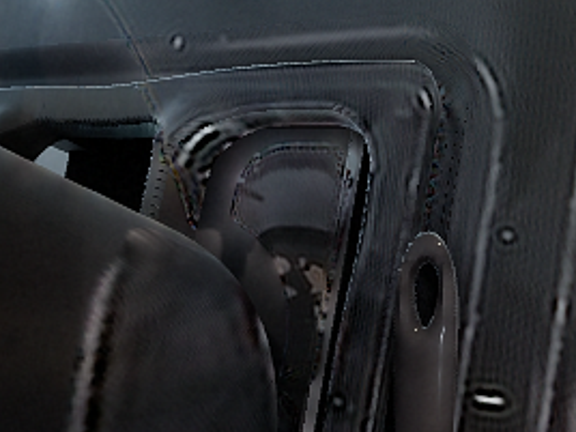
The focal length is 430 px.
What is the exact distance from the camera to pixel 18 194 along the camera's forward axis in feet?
0.341

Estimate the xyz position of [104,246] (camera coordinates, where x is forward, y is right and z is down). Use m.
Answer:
(0.109, -0.035, 0.010)

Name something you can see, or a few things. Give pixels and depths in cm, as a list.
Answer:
- spatula [428,381]: 11.1 cm

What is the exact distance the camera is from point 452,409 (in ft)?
0.353

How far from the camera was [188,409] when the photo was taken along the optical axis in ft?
0.309

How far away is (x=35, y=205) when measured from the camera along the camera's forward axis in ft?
0.343

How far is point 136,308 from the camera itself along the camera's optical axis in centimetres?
9.9

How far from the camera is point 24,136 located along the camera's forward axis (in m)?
0.262

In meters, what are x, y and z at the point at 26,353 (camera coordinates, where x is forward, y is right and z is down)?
(0.075, -0.036, 0.023)

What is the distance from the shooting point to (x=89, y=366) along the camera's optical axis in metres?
0.082

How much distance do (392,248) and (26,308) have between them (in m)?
0.091

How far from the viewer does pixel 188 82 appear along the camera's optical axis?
208 millimetres
